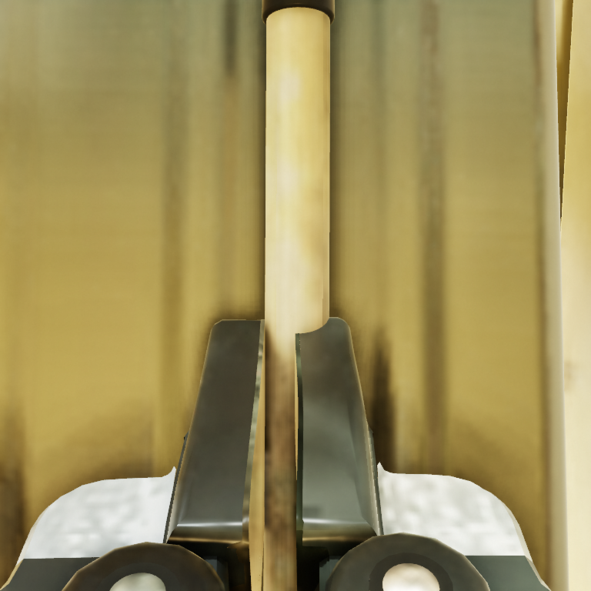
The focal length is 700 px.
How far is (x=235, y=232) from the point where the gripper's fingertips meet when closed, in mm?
21

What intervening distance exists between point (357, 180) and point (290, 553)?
0.163ft

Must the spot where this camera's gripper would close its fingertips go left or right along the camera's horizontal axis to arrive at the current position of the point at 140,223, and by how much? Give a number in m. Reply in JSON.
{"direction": "left", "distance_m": 0.020}

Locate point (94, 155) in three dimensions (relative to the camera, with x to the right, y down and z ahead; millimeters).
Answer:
(-28, -20, 97)

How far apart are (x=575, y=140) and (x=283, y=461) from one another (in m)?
0.283

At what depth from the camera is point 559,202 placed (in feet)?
0.329

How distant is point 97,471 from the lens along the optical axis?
9.4 centimetres

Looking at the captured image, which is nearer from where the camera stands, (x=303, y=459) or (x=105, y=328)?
(x=303, y=459)

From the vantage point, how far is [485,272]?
9.7cm

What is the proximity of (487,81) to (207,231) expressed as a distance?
0.147ft

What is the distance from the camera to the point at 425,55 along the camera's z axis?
0.321 feet

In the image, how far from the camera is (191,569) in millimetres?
50

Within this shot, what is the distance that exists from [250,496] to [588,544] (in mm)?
257

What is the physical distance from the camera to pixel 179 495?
60mm

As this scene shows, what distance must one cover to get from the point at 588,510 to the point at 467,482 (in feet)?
0.797

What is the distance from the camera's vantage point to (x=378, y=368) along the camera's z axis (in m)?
0.095

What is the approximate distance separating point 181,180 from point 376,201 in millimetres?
27

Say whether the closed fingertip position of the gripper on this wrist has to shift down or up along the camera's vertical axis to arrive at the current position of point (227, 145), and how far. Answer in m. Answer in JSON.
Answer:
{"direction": "up", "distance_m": 0.032}

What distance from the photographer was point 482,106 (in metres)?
0.098

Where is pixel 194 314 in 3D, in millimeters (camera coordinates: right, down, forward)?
(-14, 3, 94)

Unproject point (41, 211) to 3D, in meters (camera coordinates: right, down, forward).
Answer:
(-0.035, -0.012, 0.096)

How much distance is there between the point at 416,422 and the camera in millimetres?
94

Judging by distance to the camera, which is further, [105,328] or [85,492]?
[105,328]

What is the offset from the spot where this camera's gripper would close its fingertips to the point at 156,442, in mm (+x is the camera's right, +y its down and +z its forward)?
(-18, 8, 1)

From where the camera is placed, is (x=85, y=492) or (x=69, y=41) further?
(x=69, y=41)
